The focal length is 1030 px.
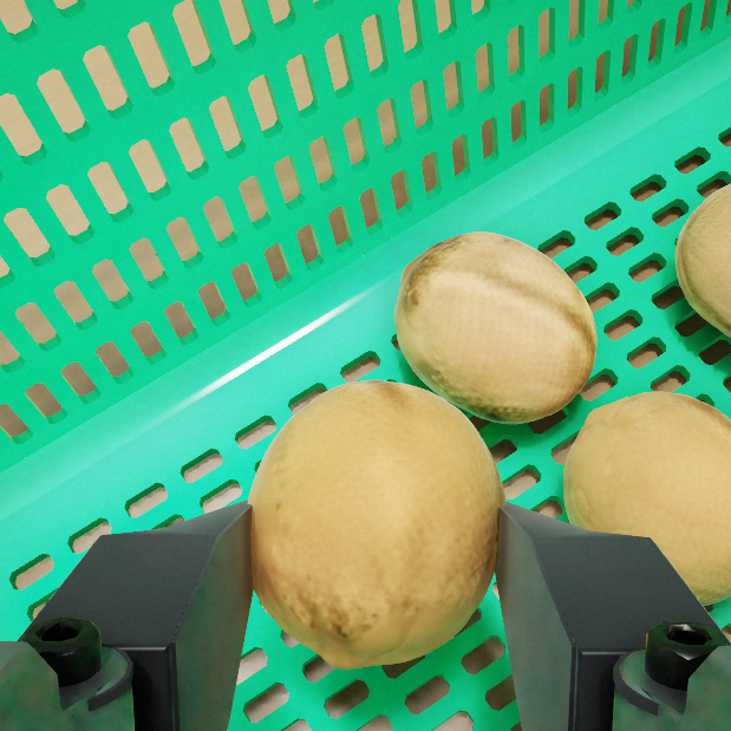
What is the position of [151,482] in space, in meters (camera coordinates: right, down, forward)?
(-0.039, 0.021, 0.189)

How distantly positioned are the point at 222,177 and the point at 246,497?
58mm

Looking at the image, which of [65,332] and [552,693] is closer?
[552,693]

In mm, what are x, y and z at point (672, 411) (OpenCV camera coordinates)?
(48, 7, 162)

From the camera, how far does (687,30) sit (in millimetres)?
209

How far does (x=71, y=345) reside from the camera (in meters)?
0.17

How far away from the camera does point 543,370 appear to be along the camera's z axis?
0.17 metres

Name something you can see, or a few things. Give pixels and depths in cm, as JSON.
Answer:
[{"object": "green plastic basket", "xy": [41, 476], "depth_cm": 18.9}, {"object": "brown walnut", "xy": [372, 463], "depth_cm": 11.8}]

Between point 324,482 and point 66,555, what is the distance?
85 millimetres

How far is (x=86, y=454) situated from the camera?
19.1cm

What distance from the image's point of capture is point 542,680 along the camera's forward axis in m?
0.09

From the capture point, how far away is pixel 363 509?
0.12 meters

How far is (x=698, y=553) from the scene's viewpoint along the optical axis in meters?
0.15

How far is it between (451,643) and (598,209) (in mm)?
92

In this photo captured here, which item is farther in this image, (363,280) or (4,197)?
(363,280)

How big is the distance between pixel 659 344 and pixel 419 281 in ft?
0.18

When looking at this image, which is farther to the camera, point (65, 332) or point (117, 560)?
point (65, 332)

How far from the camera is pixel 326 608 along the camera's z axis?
11.8cm
